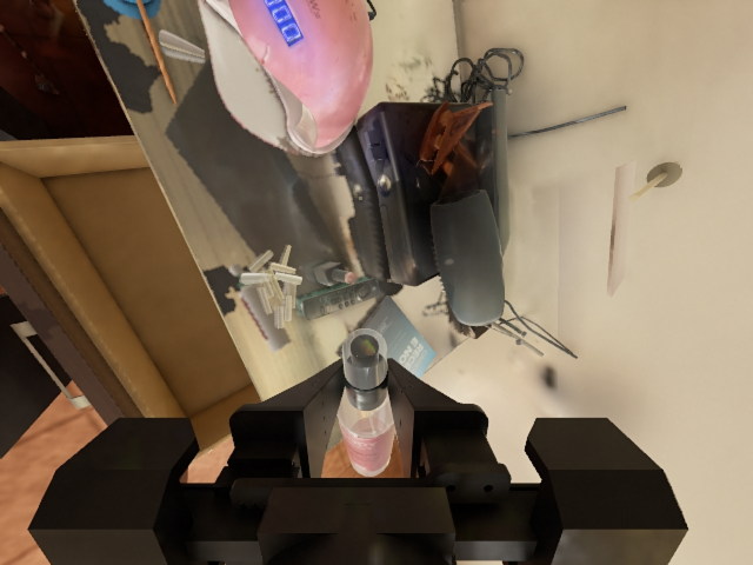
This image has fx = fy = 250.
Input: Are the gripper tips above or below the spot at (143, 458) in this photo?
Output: The gripper tips appear above the spot at (143, 458) in the photo.
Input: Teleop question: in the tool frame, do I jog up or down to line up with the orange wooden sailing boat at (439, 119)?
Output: You'd move up.
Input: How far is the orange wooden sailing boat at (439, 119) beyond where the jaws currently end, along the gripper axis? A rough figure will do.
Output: 30 cm forward.
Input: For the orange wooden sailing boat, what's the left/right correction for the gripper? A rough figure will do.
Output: Roughly 10 cm to the right.
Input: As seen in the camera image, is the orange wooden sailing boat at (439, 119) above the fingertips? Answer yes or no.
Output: Yes.
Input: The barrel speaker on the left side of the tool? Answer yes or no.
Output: No
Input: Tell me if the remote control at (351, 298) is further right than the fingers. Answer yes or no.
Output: No
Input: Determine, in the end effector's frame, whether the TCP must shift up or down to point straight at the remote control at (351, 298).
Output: Move down.
